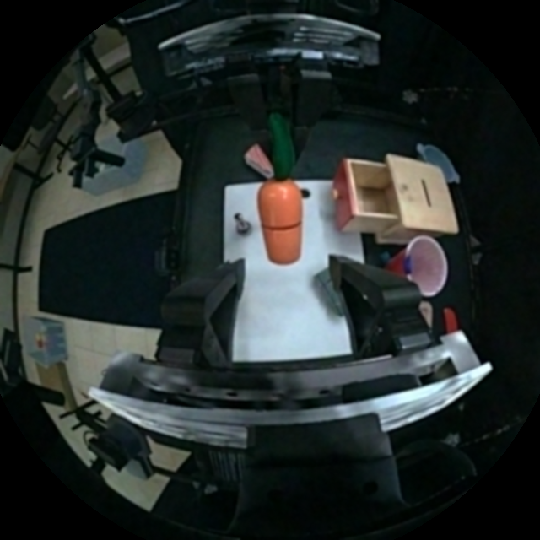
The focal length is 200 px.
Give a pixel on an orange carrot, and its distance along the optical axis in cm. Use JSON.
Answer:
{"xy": [278, 218], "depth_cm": 16.2}

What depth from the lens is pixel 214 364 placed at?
0.079 metres

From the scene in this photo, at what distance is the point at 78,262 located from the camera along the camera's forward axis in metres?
1.223

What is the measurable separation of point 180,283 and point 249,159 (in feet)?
0.986

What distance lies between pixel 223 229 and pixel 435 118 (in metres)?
0.758

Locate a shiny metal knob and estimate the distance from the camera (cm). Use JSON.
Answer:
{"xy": [246, 229], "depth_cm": 37.2}

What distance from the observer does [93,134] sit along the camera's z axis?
0.231m

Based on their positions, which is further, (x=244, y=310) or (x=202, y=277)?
(x=244, y=310)

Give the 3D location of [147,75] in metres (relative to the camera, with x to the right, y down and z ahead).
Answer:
(-0.426, -0.674, 0.383)

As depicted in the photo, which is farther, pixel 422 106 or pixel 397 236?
pixel 422 106

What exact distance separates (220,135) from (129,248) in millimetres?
1176

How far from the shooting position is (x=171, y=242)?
40.5 centimetres

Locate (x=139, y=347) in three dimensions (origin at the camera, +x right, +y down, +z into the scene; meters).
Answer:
(-0.886, 0.525, 1.128)

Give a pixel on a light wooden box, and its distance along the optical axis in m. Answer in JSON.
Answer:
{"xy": [407, 206], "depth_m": 0.280}

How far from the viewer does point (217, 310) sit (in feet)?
0.390

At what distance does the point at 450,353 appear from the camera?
53 millimetres

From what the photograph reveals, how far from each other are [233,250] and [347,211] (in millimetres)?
221

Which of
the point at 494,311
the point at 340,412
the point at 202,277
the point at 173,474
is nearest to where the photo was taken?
the point at 340,412

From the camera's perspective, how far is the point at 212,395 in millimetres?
60

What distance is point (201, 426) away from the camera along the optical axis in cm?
3.9
